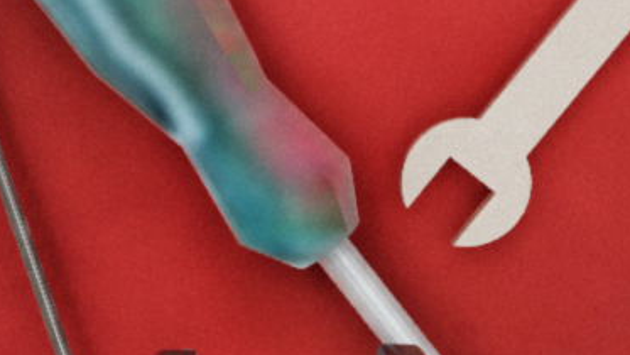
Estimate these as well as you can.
The combination wrench at (x=490, y=159) and the green handled screwdriver at (x=122, y=2) are 0.075 meters apart.
The distance from the camera to the green handled screwdriver at (x=122, y=2) is 0.179 meters.
The camera sees the combination wrench at (x=490, y=159) at a depth of 0.209 meters.
Comparing point (x=497, y=102) with point (x=137, y=24), the nearer to the camera is point (x=137, y=24).
